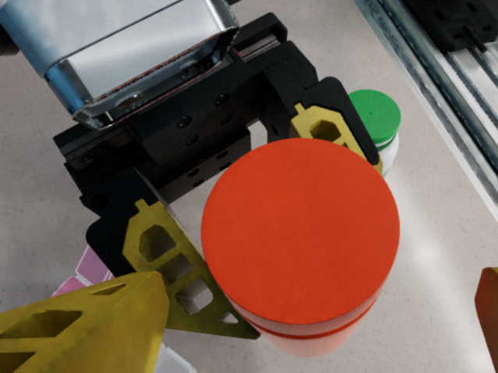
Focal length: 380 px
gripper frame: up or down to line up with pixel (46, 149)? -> down
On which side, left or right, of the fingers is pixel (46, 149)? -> left
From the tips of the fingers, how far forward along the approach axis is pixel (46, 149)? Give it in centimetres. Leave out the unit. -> 23.9
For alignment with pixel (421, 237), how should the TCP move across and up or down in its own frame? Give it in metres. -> right: 0.092, then down: 0.122
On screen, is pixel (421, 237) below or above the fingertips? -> above
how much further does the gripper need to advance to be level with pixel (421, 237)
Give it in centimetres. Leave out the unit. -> 17.9
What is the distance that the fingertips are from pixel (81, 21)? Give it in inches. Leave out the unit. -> 3.1
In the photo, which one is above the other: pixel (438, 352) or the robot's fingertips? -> the robot's fingertips
